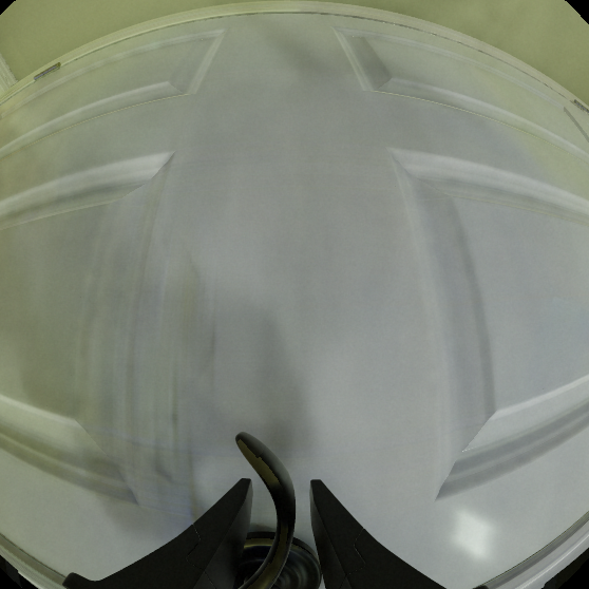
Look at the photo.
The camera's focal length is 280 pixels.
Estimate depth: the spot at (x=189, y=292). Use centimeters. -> 15.1
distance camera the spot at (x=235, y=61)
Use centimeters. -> 24.4
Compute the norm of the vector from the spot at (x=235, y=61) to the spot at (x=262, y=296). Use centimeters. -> 30.1
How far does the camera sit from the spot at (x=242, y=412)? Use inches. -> 5.2
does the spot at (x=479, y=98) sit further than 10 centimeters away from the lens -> yes
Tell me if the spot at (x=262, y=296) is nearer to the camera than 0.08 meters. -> no
